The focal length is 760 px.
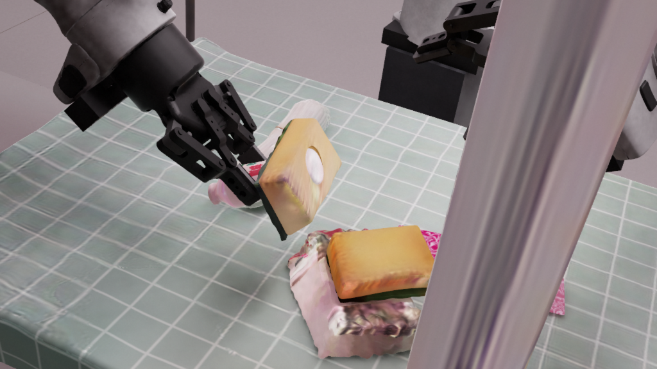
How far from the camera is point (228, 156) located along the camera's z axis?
0.69m

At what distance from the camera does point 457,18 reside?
23.08 inches

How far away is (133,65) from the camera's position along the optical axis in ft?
2.14

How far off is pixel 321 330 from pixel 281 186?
156 mm

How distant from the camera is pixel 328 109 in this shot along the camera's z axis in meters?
1.01

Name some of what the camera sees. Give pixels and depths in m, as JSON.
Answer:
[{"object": "shiny packet", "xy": [317, 295], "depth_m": 0.744}, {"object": "sponge", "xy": [276, 190], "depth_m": 0.652}]

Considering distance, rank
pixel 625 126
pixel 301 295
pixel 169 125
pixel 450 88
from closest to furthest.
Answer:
pixel 625 126, pixel 169 125, pixel 301 295, pixel 450 88

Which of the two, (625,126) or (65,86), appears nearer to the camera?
(625,126)

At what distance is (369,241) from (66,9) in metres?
0.35

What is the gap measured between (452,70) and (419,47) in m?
0.60

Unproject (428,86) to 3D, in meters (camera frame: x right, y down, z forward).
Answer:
(0.166, -0.162, 1.250)

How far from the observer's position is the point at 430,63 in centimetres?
122.7

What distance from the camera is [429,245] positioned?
2.800 ft

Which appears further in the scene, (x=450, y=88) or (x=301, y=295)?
(x=450, y=88)

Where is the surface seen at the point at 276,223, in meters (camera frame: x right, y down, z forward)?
(-0.047, 0.035, 0.676)

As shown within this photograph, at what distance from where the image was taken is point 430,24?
1201 millimetres

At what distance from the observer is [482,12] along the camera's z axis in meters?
0.57

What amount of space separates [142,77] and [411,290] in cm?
32.4
